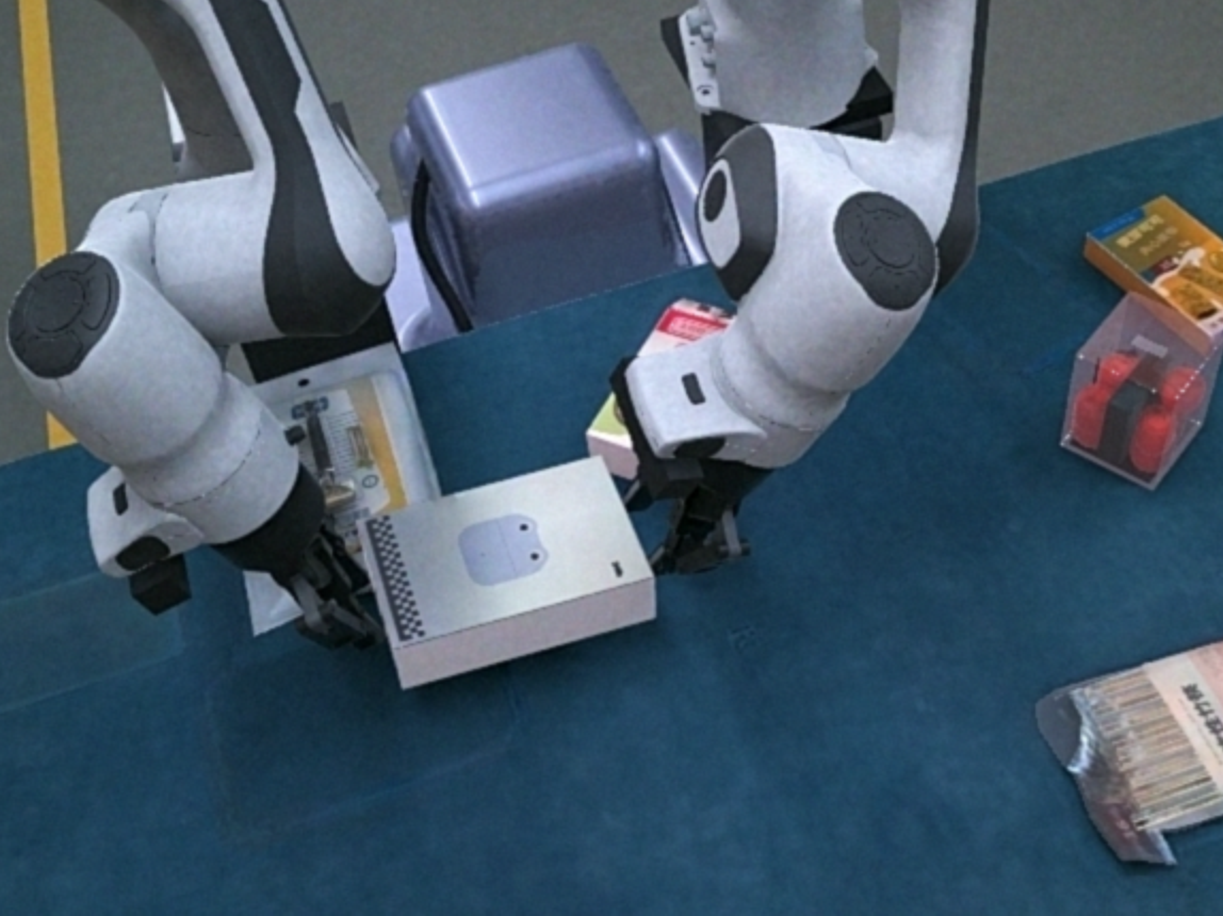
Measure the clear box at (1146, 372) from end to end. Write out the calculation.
Real size ≈ 13.0 cm
Endpoints: (1105, 466), (1174, 311)
Size in pixels = sqrt((1174 - 1105)^2 + (466 - 311)^2) = 170 px
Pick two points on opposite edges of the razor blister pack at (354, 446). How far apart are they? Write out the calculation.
Real size ≈ 6.7 cm
Endpoints: (307, 460), (387, 437)
Size in pixels = sqrt((387 - 307)^2 + (460 - 437)^2) = 83 px
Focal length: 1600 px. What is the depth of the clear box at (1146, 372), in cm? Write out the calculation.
Distance from the camera = focal length * real size / size in pixels = 1600 * 13.0 / 170 = 122.4 cm
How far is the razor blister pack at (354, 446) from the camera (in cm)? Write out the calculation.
Distance from the camera = focal length * real size / size in pixels = 1600 * 6.7 / 83 = 129.2 cm
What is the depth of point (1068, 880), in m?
1.033
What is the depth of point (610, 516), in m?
1.128
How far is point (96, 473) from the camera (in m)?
1.311
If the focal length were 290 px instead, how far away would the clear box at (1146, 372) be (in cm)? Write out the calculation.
Distance from the camera = focal length * real size / size in pixels = 290 * 13.0 / 170 = 22.2 cm
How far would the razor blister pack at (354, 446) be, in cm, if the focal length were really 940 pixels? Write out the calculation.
Distance from the camera = focal length * real size / size in pixels = 940 * 6.7 / 83 = 75.9 cm
